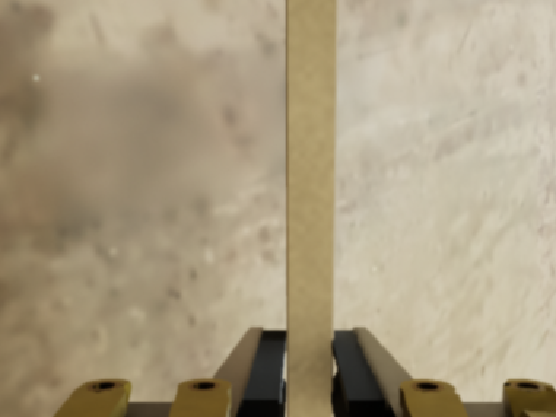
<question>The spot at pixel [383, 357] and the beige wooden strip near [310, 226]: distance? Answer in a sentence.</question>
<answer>It comes to 0.042 m.</answer>
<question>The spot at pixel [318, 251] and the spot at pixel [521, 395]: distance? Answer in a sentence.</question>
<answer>It comes to 0.074 m.</answer>
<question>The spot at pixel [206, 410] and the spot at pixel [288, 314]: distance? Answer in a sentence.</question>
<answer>It comes to 0.075 m.</answer>
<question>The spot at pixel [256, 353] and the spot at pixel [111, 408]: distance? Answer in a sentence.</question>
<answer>It comes to 0.060 m.</answer>
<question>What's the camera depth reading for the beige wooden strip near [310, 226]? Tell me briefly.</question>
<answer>Somewhere near 0.159 m.</answer>
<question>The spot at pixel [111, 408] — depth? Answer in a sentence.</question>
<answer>The camera is 0.091 m from the spot at pixel [111, 408].</answer>
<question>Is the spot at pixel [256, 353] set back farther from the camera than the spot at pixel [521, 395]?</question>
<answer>Yes</answer>
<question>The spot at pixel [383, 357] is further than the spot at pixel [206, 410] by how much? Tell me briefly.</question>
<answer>0.049 m farther.</answer>
